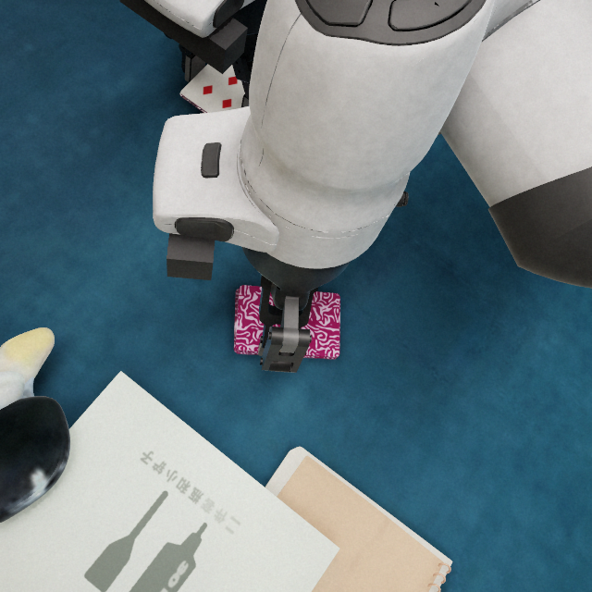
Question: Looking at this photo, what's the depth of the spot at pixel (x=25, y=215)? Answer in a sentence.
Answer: It's 0.586 m away.

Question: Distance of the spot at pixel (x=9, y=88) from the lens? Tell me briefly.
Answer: 0.624 m or so.

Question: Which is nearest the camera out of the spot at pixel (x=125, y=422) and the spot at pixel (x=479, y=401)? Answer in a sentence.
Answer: The nearer one is the spot at pixel (x=125, y=422).

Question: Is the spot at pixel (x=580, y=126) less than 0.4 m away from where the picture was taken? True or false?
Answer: true

